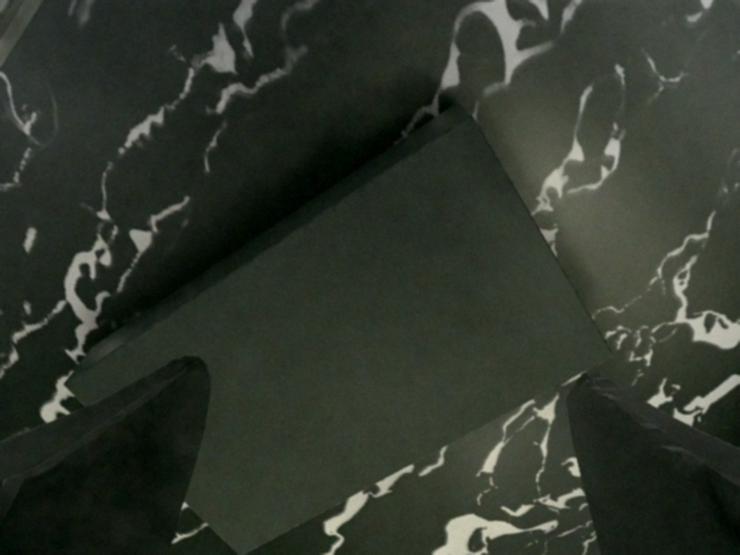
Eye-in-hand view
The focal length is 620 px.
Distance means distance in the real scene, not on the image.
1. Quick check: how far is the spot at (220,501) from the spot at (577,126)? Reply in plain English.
~18.3 cm
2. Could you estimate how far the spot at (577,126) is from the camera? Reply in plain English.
Looks like 20.4 cm.
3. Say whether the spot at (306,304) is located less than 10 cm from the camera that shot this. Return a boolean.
False
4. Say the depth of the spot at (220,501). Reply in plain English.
Maybe 22.8 cm.
